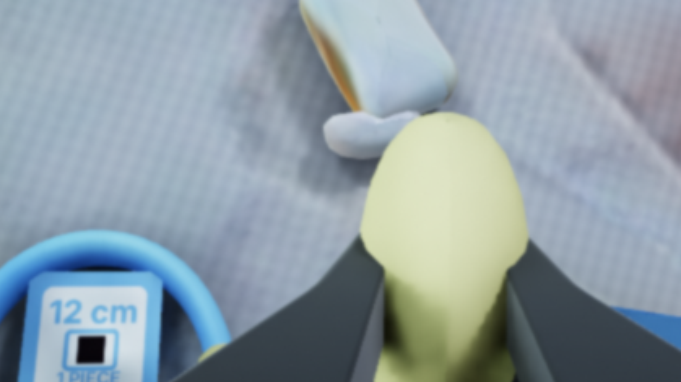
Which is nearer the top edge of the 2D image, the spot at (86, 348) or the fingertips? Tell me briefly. The fingertips are closer to the top edge than the spot at (86, 348).
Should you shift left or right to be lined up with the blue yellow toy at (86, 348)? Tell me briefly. Left, judging by the image.
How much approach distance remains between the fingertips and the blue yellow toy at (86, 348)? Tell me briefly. 140 mm from the fingertips.
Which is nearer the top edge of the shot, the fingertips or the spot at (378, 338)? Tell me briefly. The fingertips are nearer the top of the shot than the spot at (378, 338).
